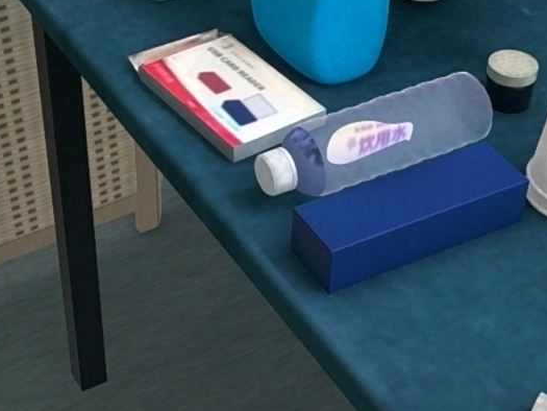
Guess how far the spot at pixel (54, 102) is from the lens. Report lengths in centimetres. Number only.
Answer: 137.0
Estimate the true distance between the clear plastic bottle located at (391, 146) and the spot at pixel (461, 14). Report lengths in centimetres. Number only.
Answer: 27.2
the clear plastic bottle located at (391, 146) vs the spot at pixel (97, 44), which is further away
Answer: spot at pixel (97, 44)
How much distance separates the camera from the dark blue box located at (328, 231)? Report lengths in centimetres. Number only.
Answer: 77.0
Please identify which of the spot at pixel (279, 218) and the spot at pixel (431, 20) is nearest the camera.
Answer: spot at pixel (279, 218)
Distance of the spot at pixel (461, 14) from the lens? Report lengths in centimetres. Number only.
Answer: 106.4
How long would a straight line from the spot at pixel (431, 20) to the dark blue box located at (328, 231) be? Report lengths in centimetres. Number only.
Answer: 35.4
what depth is the spot at pixel (226, 116) at
Report lengths in centimetres. Number only.
Answer: 90.5
